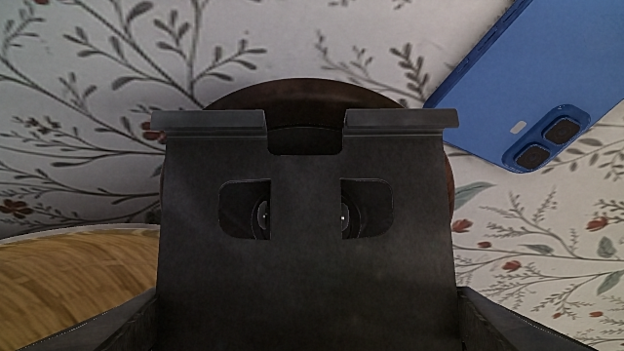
- distance camera to pixel (x=60, y=37): 0.217 meters.
- nearest to cam (pixel (x=398, y=53)|pixel (x=226, y=178)): Pixel (x=226, y=178).
- camera depth of pixel (x=526, y=53): 0.226 meters.
- camera-to-pixel (x=429, y=238) distance: 0.135 meters.
- sensor-to-pixel (x=373, y=147) distance: 0.142 meters.
- pixel (x=621, y=242) observed depth: 0.336 meters.
